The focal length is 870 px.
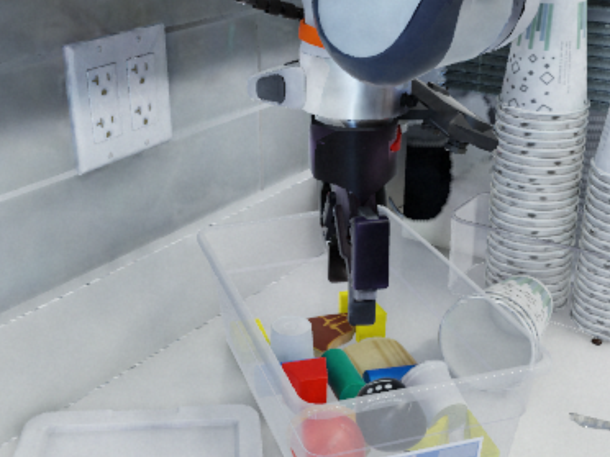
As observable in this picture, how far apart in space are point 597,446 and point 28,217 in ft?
1.684

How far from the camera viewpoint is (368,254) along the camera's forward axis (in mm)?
667

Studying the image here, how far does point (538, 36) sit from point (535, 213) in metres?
0.179

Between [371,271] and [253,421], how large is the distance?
0.598 ft

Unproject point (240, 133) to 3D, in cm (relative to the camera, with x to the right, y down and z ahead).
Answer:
(-7.0, -10.2, 93.2)

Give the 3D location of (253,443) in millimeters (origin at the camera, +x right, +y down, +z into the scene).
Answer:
(-43, 177, 726)

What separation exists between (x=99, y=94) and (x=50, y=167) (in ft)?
0.254

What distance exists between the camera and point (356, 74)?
0.548 meters

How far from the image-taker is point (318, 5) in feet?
1.749

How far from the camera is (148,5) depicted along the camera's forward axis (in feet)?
2.555

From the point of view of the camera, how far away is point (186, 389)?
32.25 inches

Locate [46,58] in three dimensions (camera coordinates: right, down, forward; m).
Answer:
(-0.212, -0.140, 0.701)

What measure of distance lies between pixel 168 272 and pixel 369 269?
0.266 m

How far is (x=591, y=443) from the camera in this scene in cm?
75.3

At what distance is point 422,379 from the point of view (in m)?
0.753

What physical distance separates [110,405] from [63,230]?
0.167 metres

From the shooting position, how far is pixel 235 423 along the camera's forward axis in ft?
2.475

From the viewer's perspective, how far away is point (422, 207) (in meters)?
1.099
